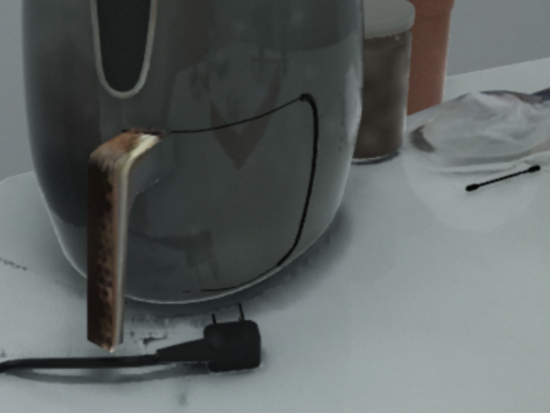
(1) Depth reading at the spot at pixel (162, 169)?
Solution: Roughly 53.7 cm.
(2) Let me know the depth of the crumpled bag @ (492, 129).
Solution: Looks like 77.3 cm.
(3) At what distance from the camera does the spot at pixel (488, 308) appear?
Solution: The spot at pixel (488, 308) sits about 63.8 cm away.
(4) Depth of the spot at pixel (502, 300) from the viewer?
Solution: I'd say 64.6 cm.
